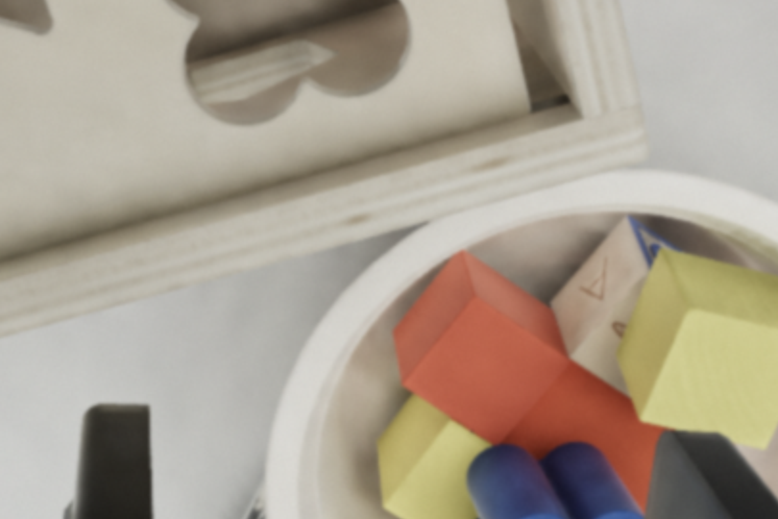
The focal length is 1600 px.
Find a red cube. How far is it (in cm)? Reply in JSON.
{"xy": [473, 350], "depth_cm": 38.2}
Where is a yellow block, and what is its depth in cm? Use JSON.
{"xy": [412, 454], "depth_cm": 39.8}
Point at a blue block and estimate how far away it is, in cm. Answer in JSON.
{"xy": [550, 514], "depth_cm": 35.5}
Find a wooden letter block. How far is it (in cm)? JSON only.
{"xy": [581, 318], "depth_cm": 39.0}
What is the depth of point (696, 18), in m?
0.394
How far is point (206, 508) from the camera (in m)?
0.446
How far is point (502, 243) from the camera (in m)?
0.406
